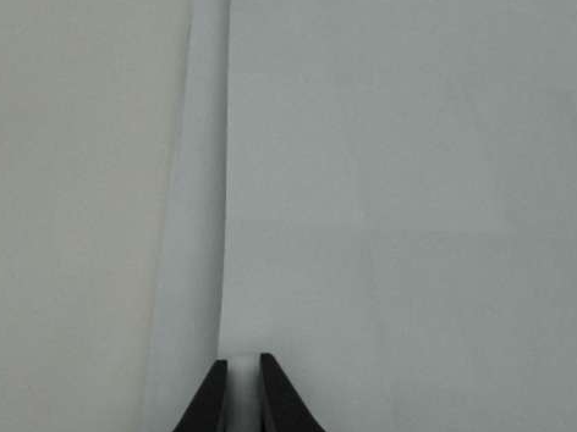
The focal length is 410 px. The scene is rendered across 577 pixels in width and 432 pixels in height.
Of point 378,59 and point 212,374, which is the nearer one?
point 212,374

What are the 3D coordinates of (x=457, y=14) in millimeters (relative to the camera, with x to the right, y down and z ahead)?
(84, -103, 214)

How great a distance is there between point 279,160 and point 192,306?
6.4cm

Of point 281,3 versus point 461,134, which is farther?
point 281,3

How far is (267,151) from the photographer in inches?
6.23

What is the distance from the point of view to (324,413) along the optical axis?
0.401ft

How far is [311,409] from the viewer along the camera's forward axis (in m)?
0.121

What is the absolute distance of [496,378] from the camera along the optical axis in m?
0.139

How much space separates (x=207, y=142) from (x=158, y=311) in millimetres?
74

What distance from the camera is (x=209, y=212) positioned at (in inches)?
6.54

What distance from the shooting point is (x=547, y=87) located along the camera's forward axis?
0.665ft

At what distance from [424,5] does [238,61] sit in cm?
10.5

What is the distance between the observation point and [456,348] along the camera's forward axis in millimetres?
141

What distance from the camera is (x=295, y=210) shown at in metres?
0.148

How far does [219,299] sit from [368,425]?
6.3 centimetres

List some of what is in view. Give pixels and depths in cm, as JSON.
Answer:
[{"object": "white printing paper", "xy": [159, 308], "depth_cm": 15.1}]

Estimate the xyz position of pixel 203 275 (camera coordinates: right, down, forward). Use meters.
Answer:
(-0.033, 0.022, 0.157)

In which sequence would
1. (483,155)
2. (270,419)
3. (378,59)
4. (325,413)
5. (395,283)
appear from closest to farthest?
1. (270,419)
2. (325,413)
3. (395,283)
4. (483,155)
5. (378,59)
